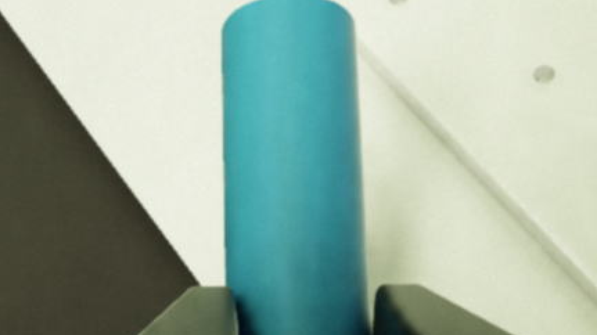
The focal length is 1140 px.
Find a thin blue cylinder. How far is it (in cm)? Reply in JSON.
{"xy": [286, 323], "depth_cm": 10.7}
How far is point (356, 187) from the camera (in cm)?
11.4
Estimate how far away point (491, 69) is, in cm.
19.1
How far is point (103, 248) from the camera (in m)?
0.219
